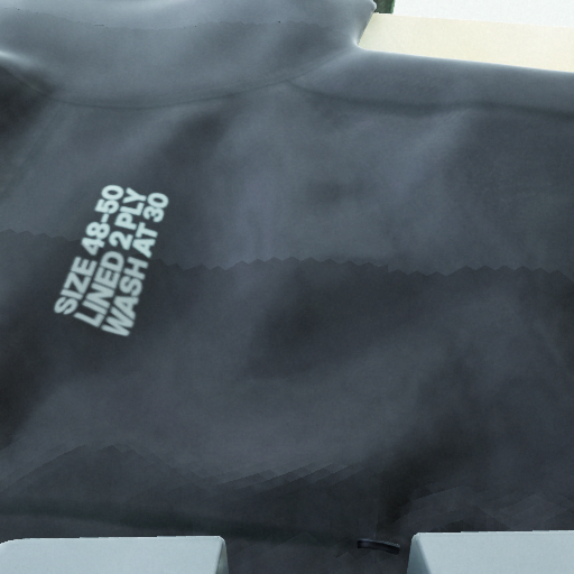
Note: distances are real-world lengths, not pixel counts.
(1) need distance the spot at <195, 394> to the spot at <287, 413>
Reply in plain English.
Solution: Roughly 30 mm in a straight line.
(2) How far off is the spot at <44, 498> from whoever took this picture? Reply in plain English.
Solution: It's roughly 174 mm from the lens.
(3) What is the distance between the camera and the spot at <293, 427>? Reply in plain English.
Solution: Approximately 182 mm.
(4) i need the depth for the spot at <283, 536>
Reply in plain English.
Solution: 171 mm or so.
(5) Distance of the spot at <410, 81> from the lens? Reply in plain English.
Solution: The depth is 229 mm.
